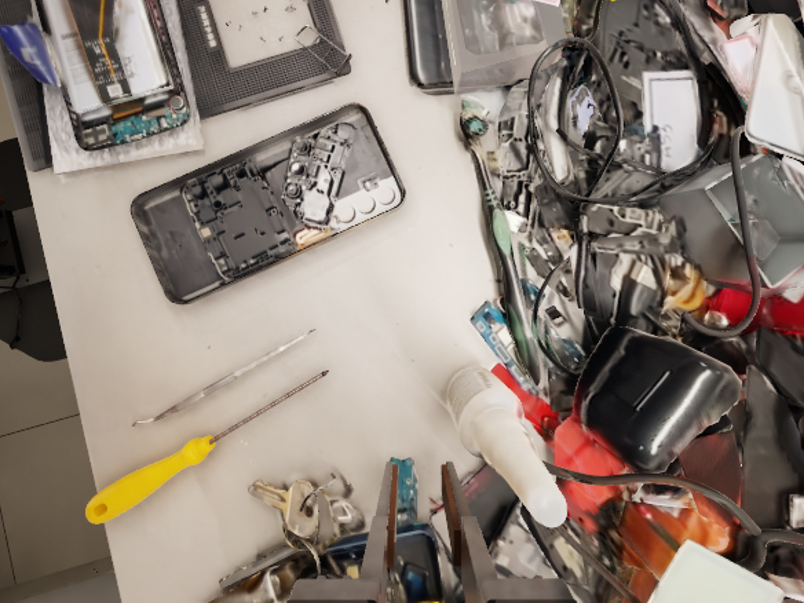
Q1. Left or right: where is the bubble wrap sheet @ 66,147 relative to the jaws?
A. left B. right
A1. A

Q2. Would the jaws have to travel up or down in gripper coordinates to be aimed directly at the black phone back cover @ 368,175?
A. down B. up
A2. B

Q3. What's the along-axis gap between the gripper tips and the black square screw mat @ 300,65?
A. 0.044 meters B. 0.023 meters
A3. B

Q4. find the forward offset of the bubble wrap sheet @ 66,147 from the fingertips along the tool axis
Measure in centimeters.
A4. 1.9 centimeters.

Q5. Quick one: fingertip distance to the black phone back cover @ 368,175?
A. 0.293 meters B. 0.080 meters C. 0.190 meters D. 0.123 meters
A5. C

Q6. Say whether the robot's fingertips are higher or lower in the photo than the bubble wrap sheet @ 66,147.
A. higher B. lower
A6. B

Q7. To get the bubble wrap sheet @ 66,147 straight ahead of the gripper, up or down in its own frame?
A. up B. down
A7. A

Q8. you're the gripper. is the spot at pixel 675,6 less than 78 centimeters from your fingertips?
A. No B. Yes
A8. B

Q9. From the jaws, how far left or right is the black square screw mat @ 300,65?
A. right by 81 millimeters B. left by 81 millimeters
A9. B

